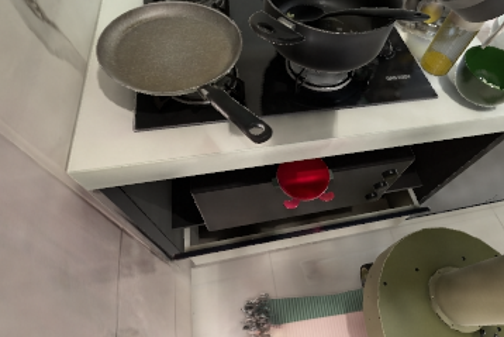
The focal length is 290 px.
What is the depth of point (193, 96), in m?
0.507
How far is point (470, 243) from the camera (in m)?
1.080
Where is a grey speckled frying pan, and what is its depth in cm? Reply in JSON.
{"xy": [175, 66], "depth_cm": 48.4}
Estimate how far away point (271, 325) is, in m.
1.171
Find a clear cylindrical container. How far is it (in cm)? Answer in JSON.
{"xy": [445, 41], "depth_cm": 55.5}
